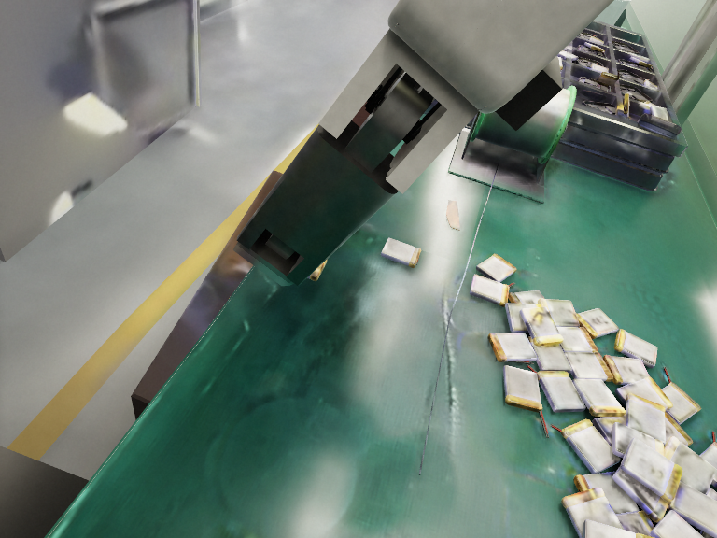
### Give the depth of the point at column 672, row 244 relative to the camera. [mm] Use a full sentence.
The point at column 672, row 244 has a depth from the camera of 427 mm.

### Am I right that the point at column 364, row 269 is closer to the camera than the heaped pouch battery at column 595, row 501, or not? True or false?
False

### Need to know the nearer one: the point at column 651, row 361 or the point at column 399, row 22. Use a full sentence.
Measured from the camera, the closer of the point at column 651, row 361 and the point at column 399, row 22 is the point at column 399, row 22.

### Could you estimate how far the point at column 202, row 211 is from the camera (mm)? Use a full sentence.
In camera coordinates, the point at column 202, row 211 has a depth of 1497 mm.

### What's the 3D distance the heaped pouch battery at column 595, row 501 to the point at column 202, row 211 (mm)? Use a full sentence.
A straight line from the heaped pouch battery at column 595, row 501 to the point at column 202, row 211 would be 1427 mm long.

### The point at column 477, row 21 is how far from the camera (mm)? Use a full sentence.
The z-distance from the camera to the point at column 477, row 21 is 123 mm.

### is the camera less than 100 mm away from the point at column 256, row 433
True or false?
False

